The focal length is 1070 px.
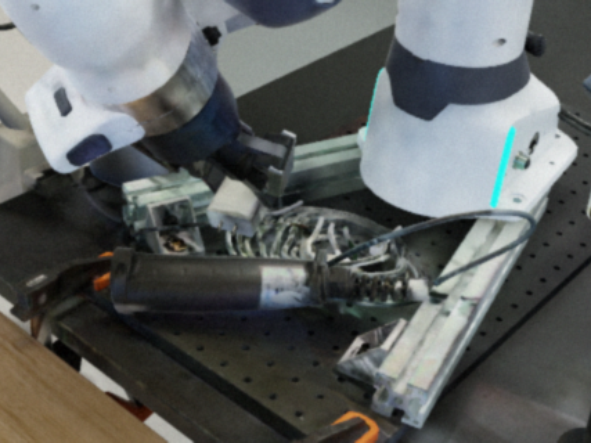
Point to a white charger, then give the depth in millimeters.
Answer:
(242,218), 846 millimeters

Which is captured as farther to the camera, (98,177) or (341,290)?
(98,177)

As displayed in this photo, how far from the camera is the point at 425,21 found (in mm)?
859

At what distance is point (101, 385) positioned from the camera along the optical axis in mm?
1803

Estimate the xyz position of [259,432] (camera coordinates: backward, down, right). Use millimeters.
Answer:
(-788, 155, -26)

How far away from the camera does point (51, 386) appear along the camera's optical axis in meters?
0.818

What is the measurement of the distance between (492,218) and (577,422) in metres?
0.201

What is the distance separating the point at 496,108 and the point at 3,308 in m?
1.283

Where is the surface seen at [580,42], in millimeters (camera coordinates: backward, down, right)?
(-1396, -234, 372)

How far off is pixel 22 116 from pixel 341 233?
0.326 metres

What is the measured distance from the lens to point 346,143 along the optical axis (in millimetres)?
1037

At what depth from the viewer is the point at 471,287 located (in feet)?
2.831

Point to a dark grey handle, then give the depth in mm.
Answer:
(133, 269), 849 mm

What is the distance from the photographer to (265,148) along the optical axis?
77.0 cm

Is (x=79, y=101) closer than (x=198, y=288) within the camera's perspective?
Yes

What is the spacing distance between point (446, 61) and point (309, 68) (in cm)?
42.5

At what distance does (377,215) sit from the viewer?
1.009 m

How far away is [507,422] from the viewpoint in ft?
2.671

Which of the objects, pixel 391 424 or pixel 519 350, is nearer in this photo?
pixel 391 424
